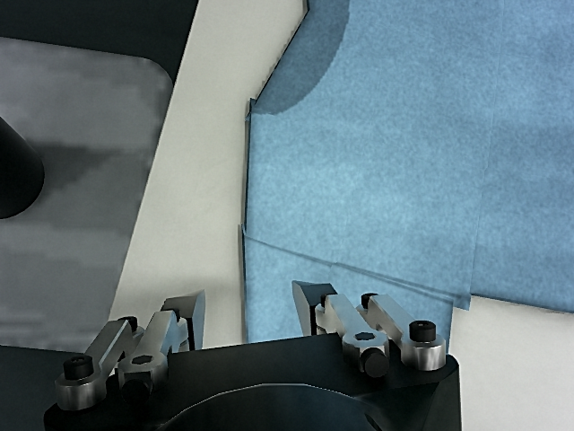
the spot at pixel 566,69 L/R of the gripper: Right.
tool tip to the spot at pixel 258,103: 4.4 in.
planar gripper move to the spot at pixel 525,294: Right 5.8 in / down 0.5 in.
Vertical direction from the tool axis to the spot at pixel 566,69 in wrist view: Up.
end effector advance needed to reach the spot at pixel 566,69: 2.8 in.
